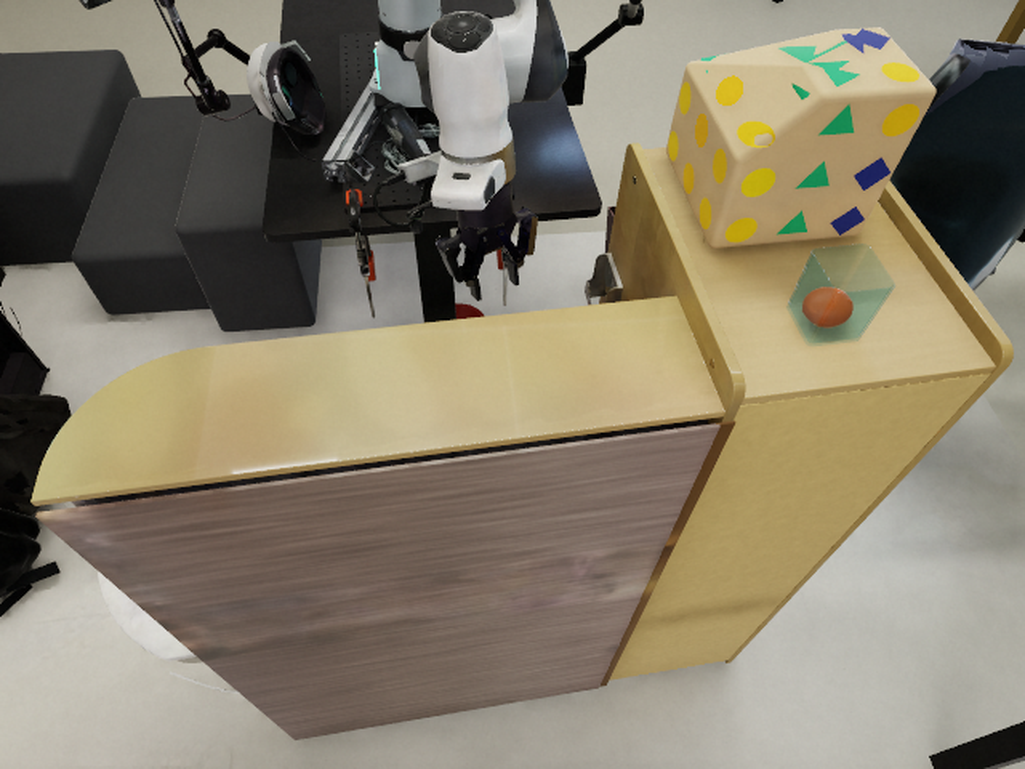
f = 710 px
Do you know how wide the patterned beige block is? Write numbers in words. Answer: Two hundred sixty-four millimetres
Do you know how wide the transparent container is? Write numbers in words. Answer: Seventy-eight millimetres
